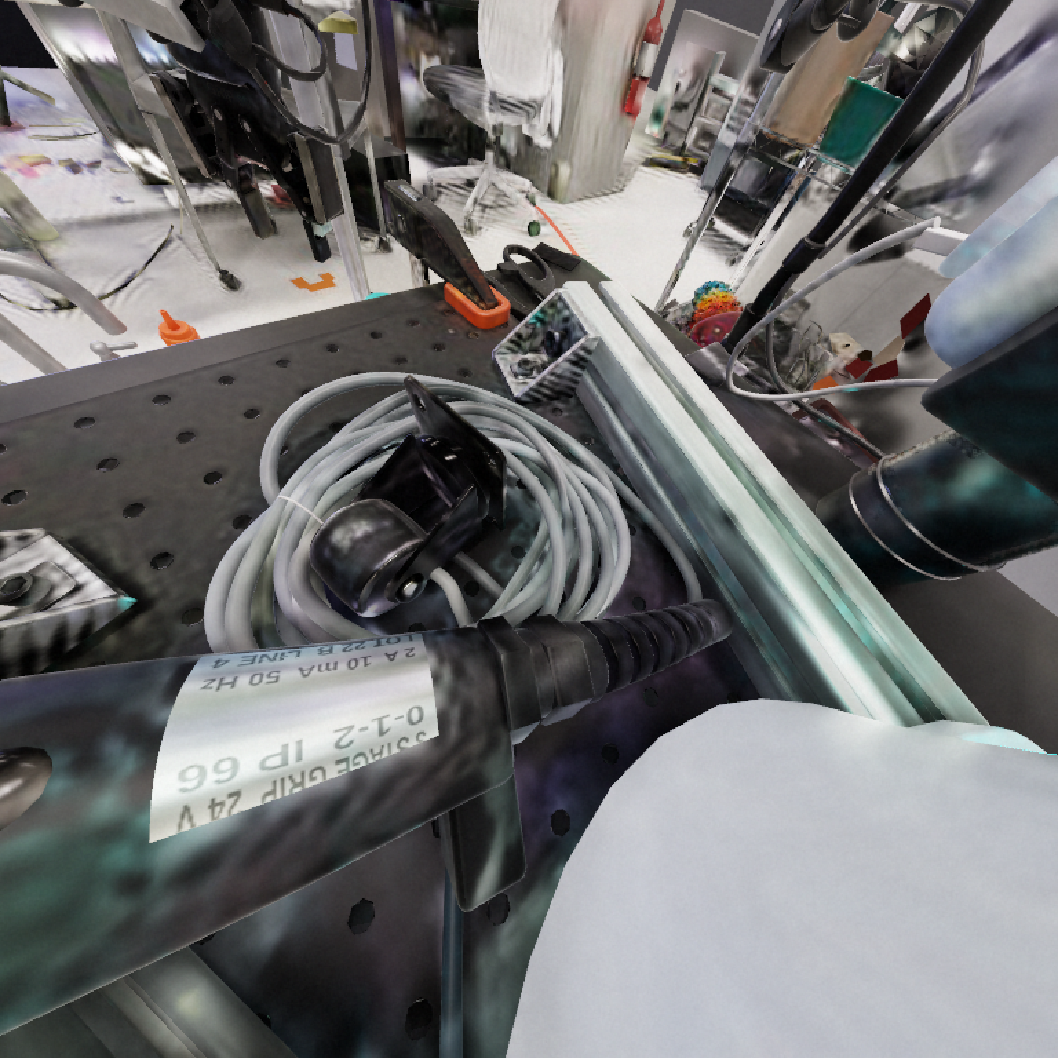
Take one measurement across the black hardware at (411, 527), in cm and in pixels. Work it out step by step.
True span ≈ 6.6 cm
Edges: (361, 615), (471, 424)
Span in the image = √((471 − 361)² + (615 − 424)²) = 220 px
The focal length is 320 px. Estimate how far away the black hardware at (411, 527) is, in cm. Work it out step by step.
Distance = focal length × true span ÷ span in the image = 320 × 6.6 ÷ 220 = 9.6 cm
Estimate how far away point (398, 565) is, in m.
0.098
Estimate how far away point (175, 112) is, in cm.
28.2
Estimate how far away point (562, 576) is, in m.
0.112
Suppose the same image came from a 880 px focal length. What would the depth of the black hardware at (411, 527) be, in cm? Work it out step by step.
Distance = focal length × true span ÷ span in the image = 880 × 6.6 ÷ 220 = 26.4 cm
